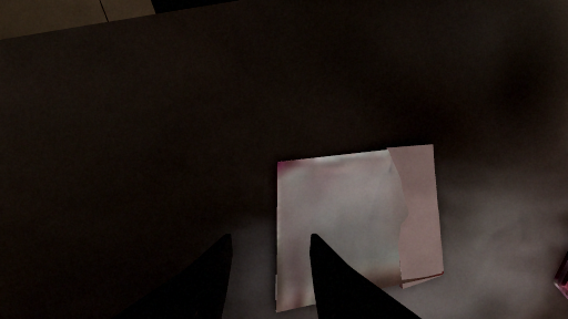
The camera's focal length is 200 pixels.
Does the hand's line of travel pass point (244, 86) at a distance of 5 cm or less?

nope

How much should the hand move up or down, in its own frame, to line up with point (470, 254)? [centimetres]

9.2 down

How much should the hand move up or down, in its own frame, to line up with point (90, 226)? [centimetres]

1.3 down

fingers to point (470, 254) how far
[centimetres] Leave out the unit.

24.0

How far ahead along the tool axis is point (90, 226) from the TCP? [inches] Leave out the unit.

1.3

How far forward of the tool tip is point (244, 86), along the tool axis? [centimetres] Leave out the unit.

9.1

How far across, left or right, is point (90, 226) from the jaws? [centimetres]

12.5 left

